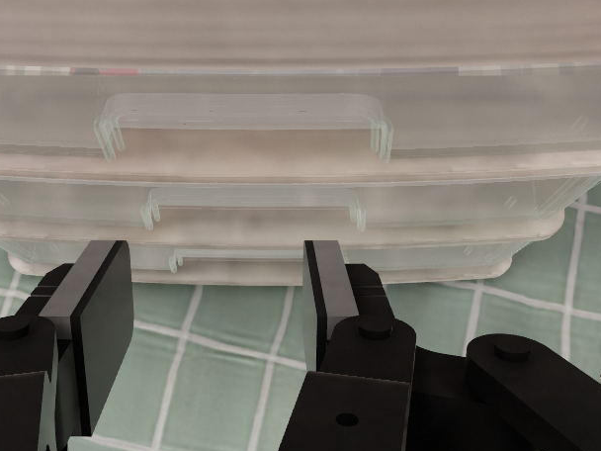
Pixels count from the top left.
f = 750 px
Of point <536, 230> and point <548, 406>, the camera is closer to point <548, 406>.
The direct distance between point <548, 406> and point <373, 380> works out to 2.2 cm.
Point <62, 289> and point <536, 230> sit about 18.0 cm from each other.
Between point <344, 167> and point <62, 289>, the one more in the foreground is point <62, 289>.
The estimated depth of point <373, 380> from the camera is 8.8 cm.
